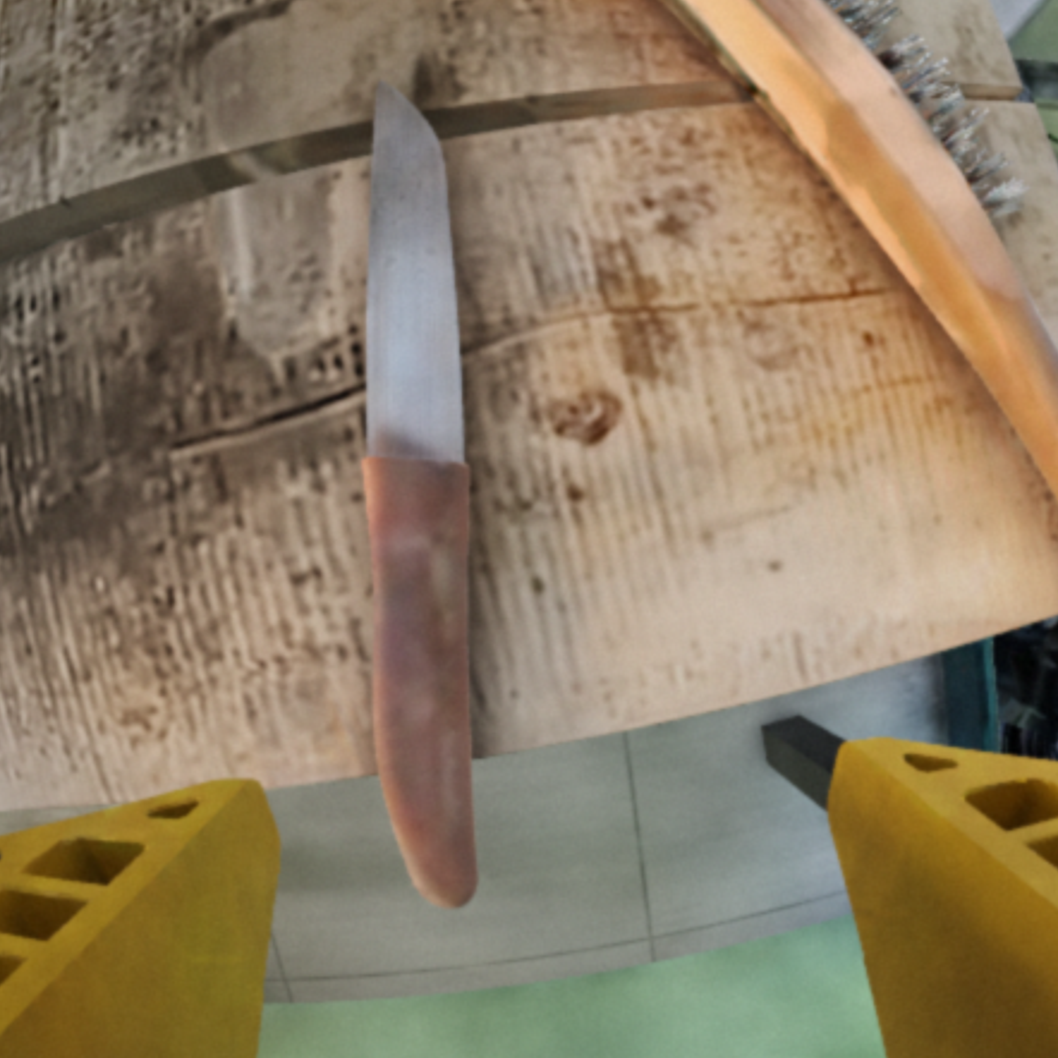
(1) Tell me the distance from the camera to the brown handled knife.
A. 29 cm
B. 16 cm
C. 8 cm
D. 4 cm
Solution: B
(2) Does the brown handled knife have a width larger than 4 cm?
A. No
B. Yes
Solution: A
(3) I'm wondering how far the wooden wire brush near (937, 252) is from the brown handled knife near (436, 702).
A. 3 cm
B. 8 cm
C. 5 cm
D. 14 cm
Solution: D
